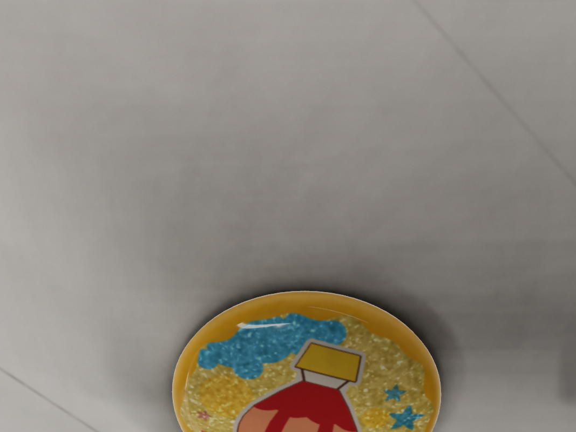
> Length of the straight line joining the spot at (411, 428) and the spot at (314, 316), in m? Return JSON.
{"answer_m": 0.027}
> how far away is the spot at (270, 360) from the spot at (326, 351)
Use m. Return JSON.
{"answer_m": 0.009}
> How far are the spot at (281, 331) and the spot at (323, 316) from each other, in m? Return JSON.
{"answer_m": 0.007}
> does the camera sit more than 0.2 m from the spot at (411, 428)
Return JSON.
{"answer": false}
